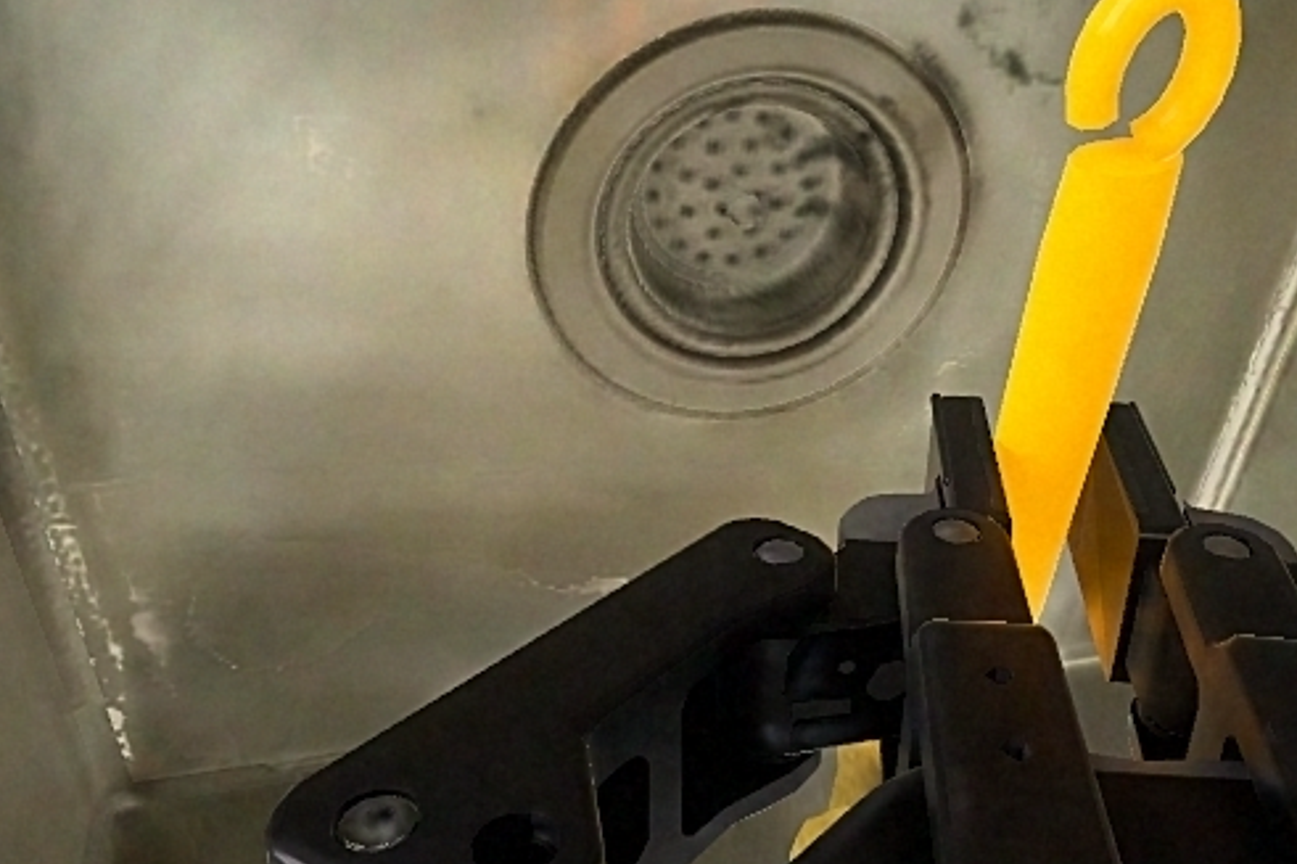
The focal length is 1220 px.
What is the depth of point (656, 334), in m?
0.320
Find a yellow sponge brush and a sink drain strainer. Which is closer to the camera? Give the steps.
Yellow sponge brush: pixel (1031, 439), depth ~ 15.1 cm
Sink drain strainer: pixel (775, 247), depth ~ 34.0 cm
Comparison: 15.1 < 34.0
Answer: yellow sponge brush
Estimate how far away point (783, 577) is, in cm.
11.6
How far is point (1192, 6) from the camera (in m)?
0.114
